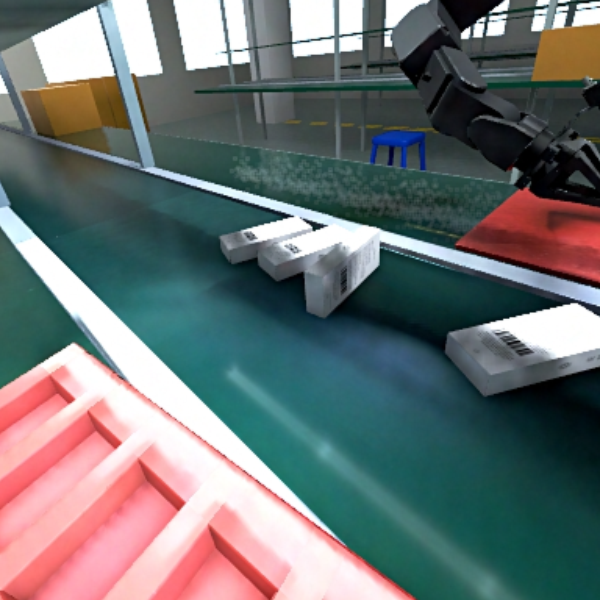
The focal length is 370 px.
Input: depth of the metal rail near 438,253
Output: I'd estimate 0.580 m.
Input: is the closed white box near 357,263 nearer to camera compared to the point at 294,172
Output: yep
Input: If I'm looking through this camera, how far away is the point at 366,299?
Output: Depth: 0.513 m.
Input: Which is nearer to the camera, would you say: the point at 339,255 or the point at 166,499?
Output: Pretty sure it's the point at 166,499.
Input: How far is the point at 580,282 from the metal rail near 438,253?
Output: ~0.174 m
